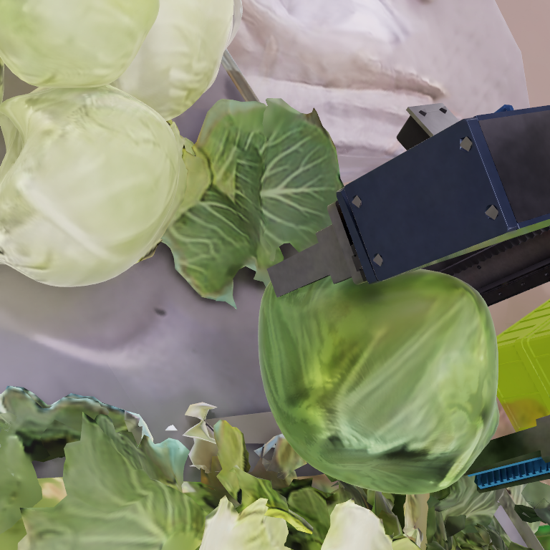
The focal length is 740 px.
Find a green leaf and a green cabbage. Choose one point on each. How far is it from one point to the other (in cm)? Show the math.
Green leaf: pixel (279, 187), depth ≈ 62.9 cm
Green cabbage: pixel (420, 399), depth ≈ 36.6 cm
Gap in the image plane ≈ 15.2 cm
Depth gap = 62.9 - 36.6 = 26.3 cm
Straight-line distance = √(gap in the image plane² + depth gap²) = √(15.2² + 26.3²) = 30.4 cm
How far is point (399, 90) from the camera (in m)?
0.838
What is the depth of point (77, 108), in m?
0.428
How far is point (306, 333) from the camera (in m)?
0.377
